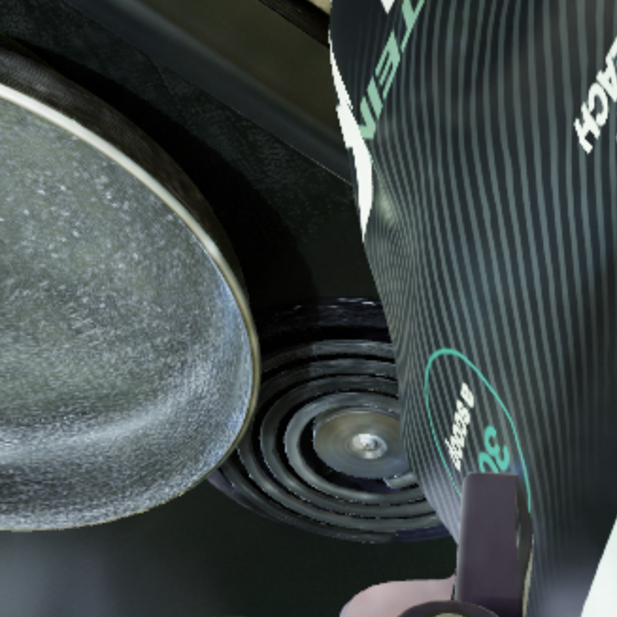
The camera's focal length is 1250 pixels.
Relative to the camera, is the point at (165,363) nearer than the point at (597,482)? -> No
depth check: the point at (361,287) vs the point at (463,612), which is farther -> point at (361,287)
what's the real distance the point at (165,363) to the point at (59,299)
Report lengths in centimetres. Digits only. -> 5.5
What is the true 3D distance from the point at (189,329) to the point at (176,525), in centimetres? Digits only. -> 17.9
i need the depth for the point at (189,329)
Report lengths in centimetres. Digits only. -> 55.3
